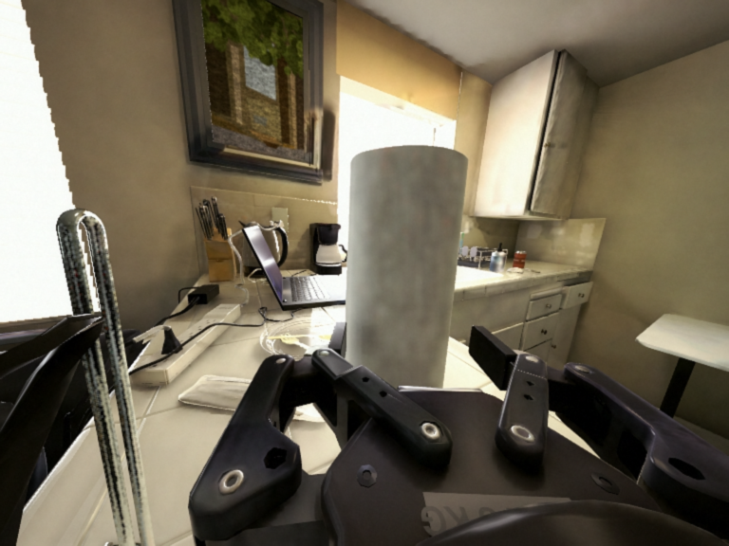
- I'm wondering how far the spot at <341, 327> is from the metal paper towel holder at <105, 298>. Give it in cm.
- 10.2cm
- I want to know how far the black appliance at <327, 230> is from the camera. Give it in cm.
- 102.2cm
- Identify the one closer to the camera: the dish rack at <478, 266> or the laptop at <315, 290>.
- the laptop
- So how far is the spot at <495, 439> from the dish rack at <478, 266>? Give it in cm.
- 151.8cm
- Work out how far the spot at <495, 439> is from the camera's viewpoint. Give it in cm.
- 6.4cm
- Tell me: the metal paper towel holder at <105, 298> or the spot at <432, 90>, which is nearer the camera?
- the metal paper towel holder at <105, 298>
